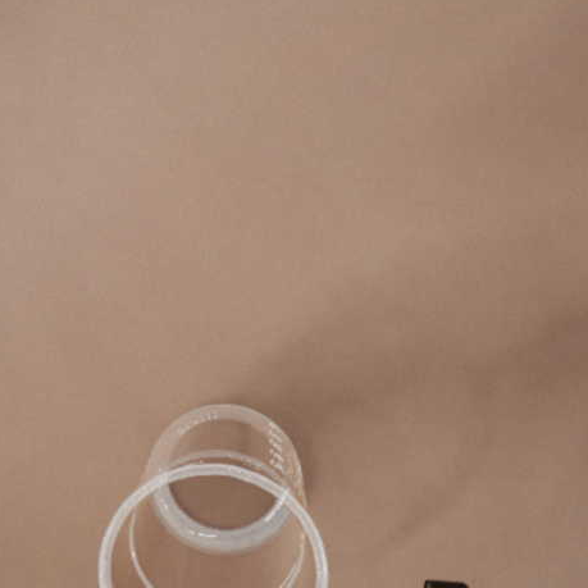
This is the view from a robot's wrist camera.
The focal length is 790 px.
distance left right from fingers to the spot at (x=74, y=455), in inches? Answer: Probably 1.7 inches to the left.
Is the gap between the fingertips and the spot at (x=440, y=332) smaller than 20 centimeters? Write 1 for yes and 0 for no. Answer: 1
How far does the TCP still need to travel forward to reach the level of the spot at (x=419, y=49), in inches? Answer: Estimated 2.7 inches.
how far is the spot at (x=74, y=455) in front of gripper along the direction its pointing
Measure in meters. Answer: 0.069 meters more.
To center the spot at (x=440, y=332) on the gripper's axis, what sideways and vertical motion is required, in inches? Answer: You'd move 2.4 inches to the right and 1.6 inches up.
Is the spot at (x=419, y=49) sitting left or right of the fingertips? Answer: Confirmed: right.
